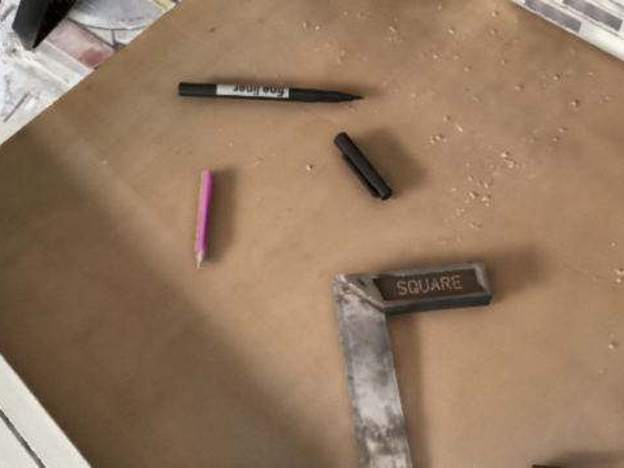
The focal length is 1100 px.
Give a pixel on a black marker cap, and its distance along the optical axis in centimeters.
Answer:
[364, 164], 78.8 centimeters

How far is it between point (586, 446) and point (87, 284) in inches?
13.55

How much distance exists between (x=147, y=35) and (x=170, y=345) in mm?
276

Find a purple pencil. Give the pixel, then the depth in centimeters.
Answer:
(203, 219), 76.5 centimeters

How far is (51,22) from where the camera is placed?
0.77 m

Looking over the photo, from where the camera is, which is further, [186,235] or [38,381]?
[186,235]

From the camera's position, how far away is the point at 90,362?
71.2cm

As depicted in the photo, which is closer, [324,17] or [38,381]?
[38,381]

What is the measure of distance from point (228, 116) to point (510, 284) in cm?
24.5

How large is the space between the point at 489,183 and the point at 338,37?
0.18m

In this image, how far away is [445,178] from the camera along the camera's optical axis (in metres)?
0.80

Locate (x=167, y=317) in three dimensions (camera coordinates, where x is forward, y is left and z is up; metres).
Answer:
(0.731, 0.097, -0.056)

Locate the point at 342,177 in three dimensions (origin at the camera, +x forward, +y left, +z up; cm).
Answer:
(79.6, -2.2, 4.1)

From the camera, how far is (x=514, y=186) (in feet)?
2.61

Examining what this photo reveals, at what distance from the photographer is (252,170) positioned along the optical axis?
798mm

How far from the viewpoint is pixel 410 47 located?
2.841 ft

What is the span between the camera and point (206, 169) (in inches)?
31.39

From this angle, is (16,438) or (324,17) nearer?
(16,438)

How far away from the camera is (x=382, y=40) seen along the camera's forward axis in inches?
34.21
